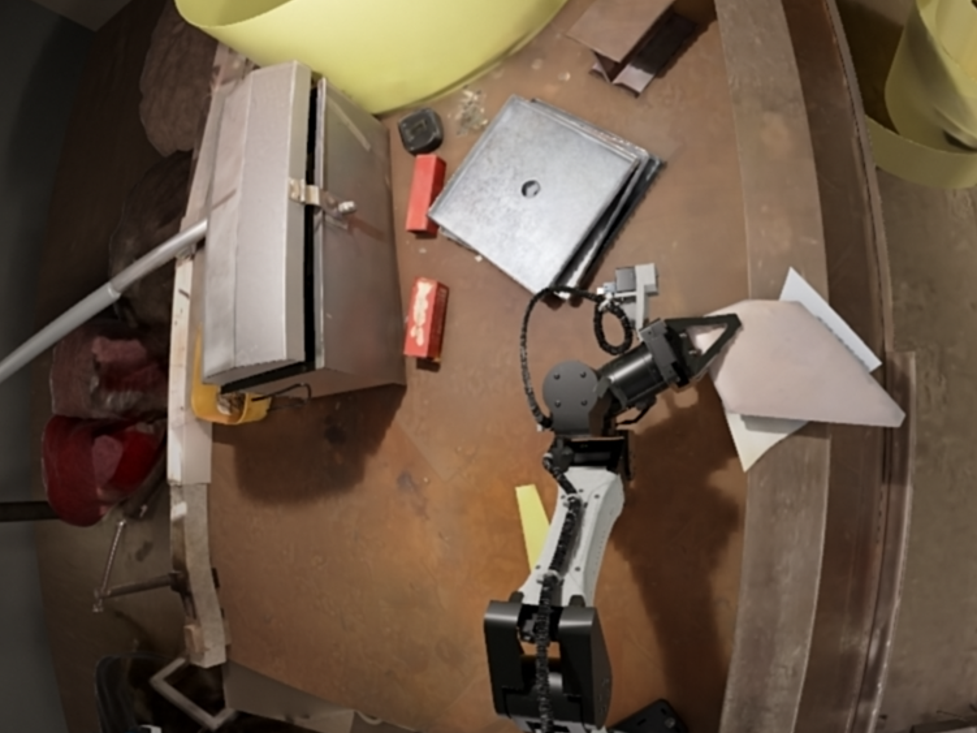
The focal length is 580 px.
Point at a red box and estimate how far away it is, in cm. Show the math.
Position in the image: (432, 307)
Opposite edges: (422, 359), (432, 280)
Size in the image = √((432 - 422)² + (359 - 280)²) = 80 px
Real size ≈ 11.7 cm
Depth = focal length × real size / size in the image = 580 × 11.7 / 80 = 84.8 cm
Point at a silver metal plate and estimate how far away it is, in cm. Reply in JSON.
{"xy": [497, 180], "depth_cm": 82.1}
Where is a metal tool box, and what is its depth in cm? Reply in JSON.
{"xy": [344, 302], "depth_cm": 76.9}
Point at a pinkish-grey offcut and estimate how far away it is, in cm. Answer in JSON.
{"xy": [812, 361], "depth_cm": 54.4}
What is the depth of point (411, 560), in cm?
86.1
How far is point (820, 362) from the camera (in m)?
0.54
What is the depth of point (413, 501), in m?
0.87
